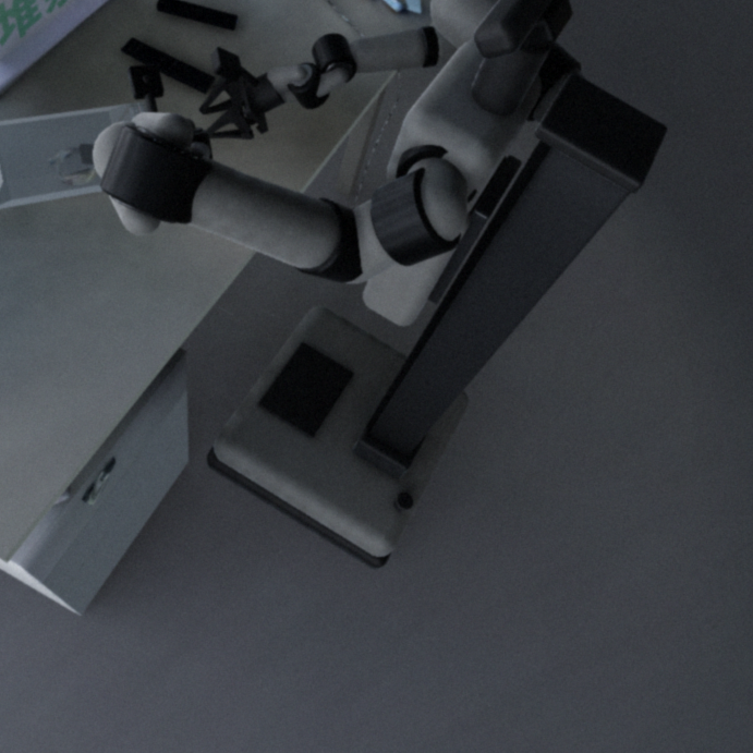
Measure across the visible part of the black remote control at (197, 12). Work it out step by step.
True size ≈ 15.3 cm
Endpoints: (157, 2), (236, 23)
Size in pixels = √((236 - 157)² + (23 - 2)²) = 82 px
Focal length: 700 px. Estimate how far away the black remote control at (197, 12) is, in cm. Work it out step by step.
Depth = focal length · true size / size in pixels = 700 · 15.3 / 82 = 130.6 cm
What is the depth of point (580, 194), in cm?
78.7
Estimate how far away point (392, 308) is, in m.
1.07
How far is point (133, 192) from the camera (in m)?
0.62
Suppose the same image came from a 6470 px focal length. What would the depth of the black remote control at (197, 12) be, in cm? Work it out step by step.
Depth = focal length · true size / size in pixels = 6470 · 15.3 / 82 = 1207.2 cm
